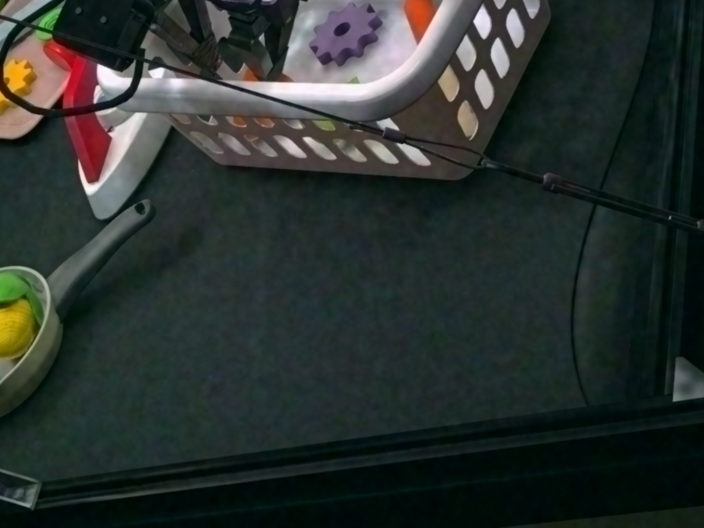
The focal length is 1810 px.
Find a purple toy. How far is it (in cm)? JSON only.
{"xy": [354, 37], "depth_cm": 125.0}
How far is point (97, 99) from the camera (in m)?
1.321
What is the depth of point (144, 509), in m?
1.064
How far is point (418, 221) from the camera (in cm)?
112.1
